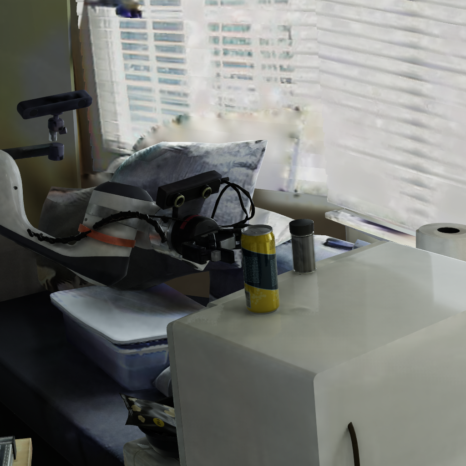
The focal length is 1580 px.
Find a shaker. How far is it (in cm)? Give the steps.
Pixel: (306, 258)
Edges: (302, 234), (304, 273)
Size in the image = √((304 − 302)² + (273 − 234)²) = 39 px
Physical size ≈ 7.3 cm
Distance = focal length × physical size ÷ size in the image = 1580 × 7.3 ÷ 39 = 295.7 cm
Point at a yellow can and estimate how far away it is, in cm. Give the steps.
Pixel: (255, 275)
Edges: (256, 224), (263, 314)
Size in the image = √((263 − 256)² + (314 − 224)²) = 90 px
Physical size ≈ 15.1 cm
Distance = focal length × physical size ÷ size in the image = 1580 × 15.1 ÷ 90 = 265.1 cm
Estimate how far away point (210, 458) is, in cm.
267.0
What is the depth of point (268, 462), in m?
2.542
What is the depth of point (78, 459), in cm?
416.9
